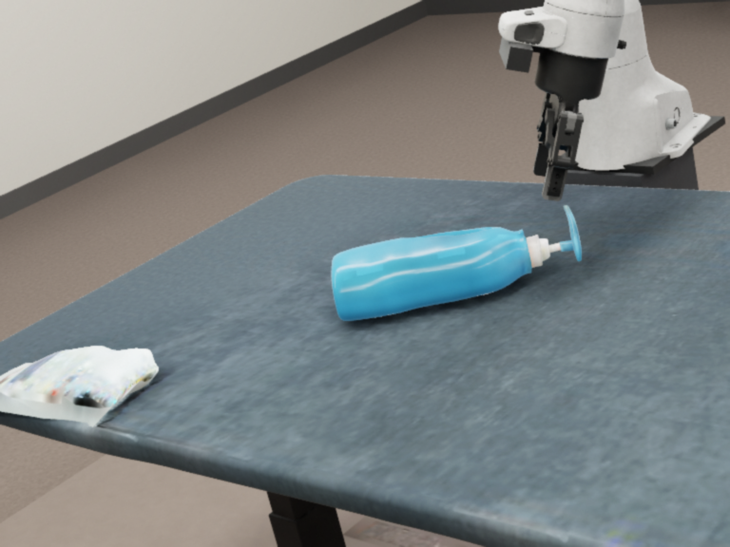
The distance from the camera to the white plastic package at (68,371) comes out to 1.6m.
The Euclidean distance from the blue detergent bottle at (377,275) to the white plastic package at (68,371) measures 0.4m.
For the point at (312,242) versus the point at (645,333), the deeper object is the point at (312,242).
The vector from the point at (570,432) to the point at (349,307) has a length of 0.4m.
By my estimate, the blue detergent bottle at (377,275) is 1.6m from the camera.
